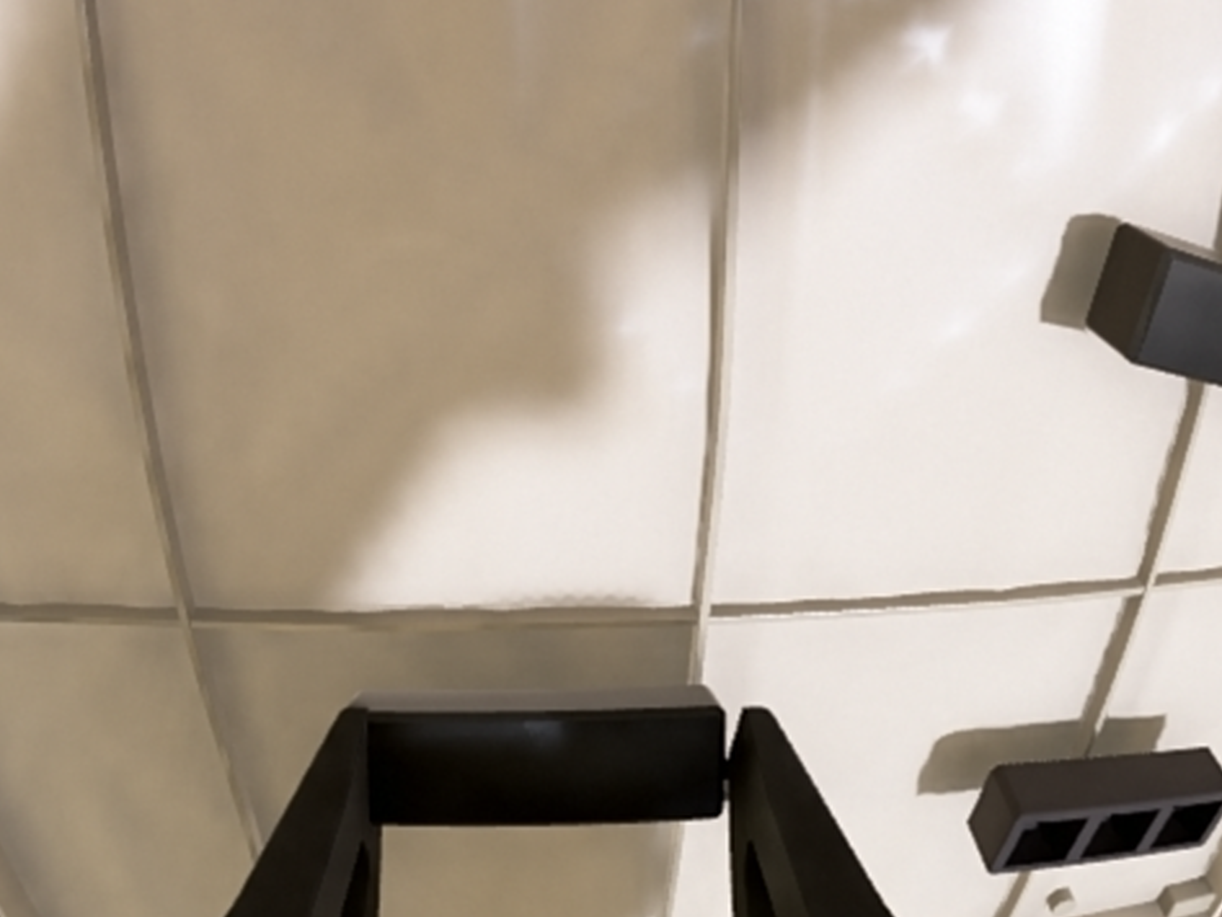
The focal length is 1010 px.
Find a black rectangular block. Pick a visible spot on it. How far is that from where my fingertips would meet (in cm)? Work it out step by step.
Where the fingertips would meet: pixel (555, 735), depth ≈ 11.6 cm
Black rectangular block: pixel (592, 758), depth ≈ 10.9 cm
Ahead = object depth - fingertip depth = 10.9 - 11.6 = -0.7 cm
Right of the fingertips ≈ 0.4 cm
Down from the fingertips ≈ 0.1 cm
Straight-line distance = √(ahead² + right² + down²) = √((-0.7)² + 0.4² + 0.1²) = 0.8 cm
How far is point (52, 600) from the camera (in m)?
0.131
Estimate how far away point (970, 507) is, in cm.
12.6
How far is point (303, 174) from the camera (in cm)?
10.5
